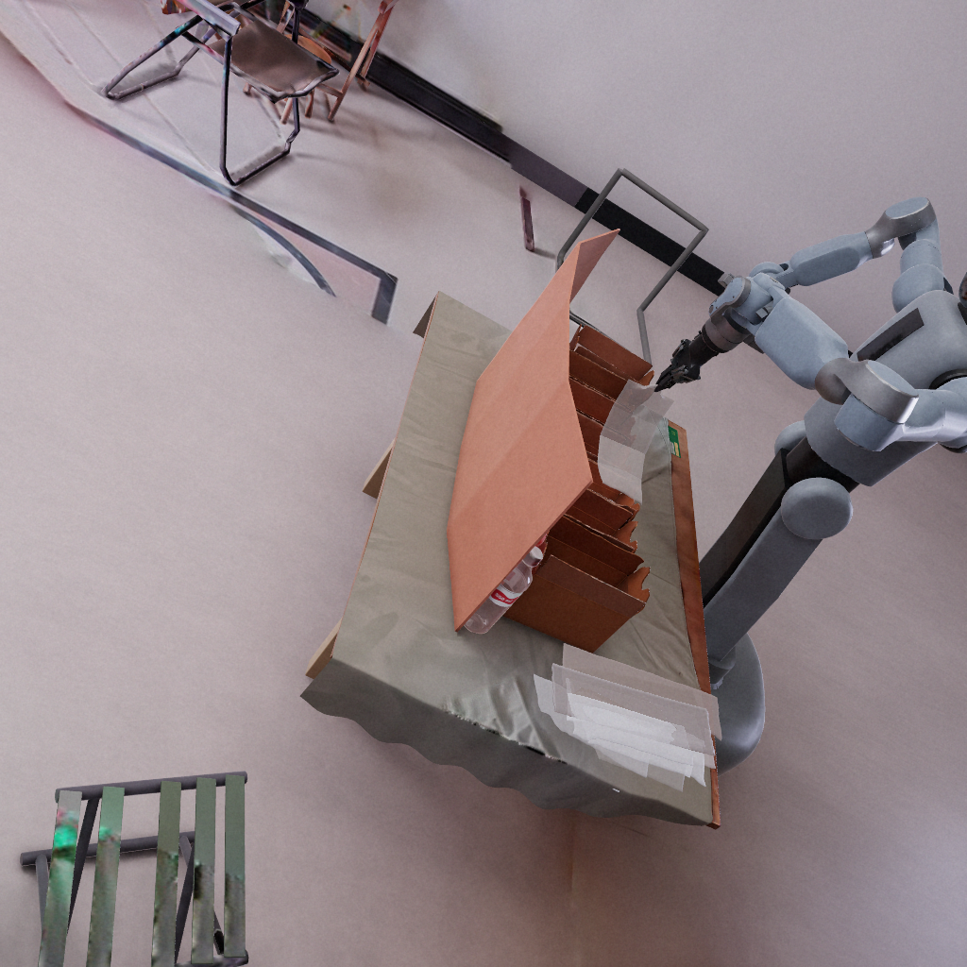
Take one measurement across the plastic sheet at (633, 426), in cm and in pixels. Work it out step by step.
Real size: about 22.6 cm
Edges: (614, 489), (647, 385)
Size in the image = sqrt((647 - 614)^2 + (489 - 385)^2) = 109 px
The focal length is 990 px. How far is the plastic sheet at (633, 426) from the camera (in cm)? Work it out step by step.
Distance = focal length * real size / size in the image = 990 * 22.6 / 109 = 205.3 cm
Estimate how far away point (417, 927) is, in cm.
194.9
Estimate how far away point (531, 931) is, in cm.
207.3
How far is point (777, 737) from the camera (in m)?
2.910
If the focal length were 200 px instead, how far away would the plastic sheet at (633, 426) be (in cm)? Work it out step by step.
Distance = focal length * real size / size in the image = 200 * 22.6 / 109 = 41.5 cm
